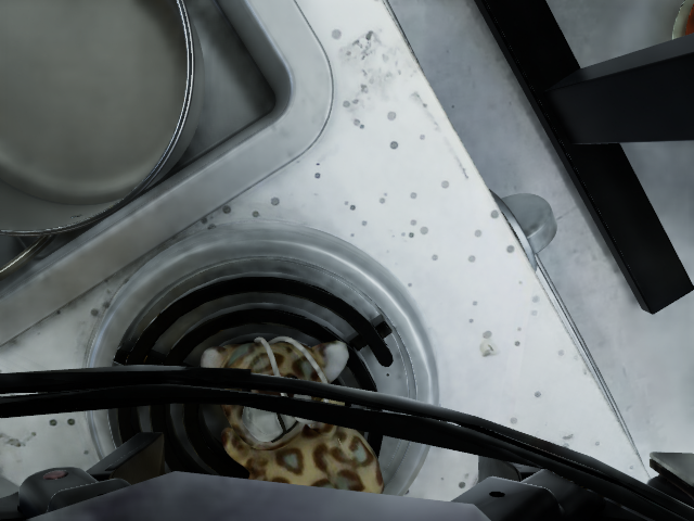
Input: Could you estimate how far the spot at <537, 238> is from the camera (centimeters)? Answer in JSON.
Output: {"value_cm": 25.3}
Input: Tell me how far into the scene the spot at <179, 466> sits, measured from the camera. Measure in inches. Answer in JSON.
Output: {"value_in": 8.2}
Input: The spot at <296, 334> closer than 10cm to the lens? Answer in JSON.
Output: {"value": false}
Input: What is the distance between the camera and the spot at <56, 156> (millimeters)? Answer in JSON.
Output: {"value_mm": 266}
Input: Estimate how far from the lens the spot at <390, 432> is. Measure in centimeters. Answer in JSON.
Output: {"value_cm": 7.4}
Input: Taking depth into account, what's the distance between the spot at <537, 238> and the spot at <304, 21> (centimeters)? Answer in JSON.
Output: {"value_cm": 13.5}
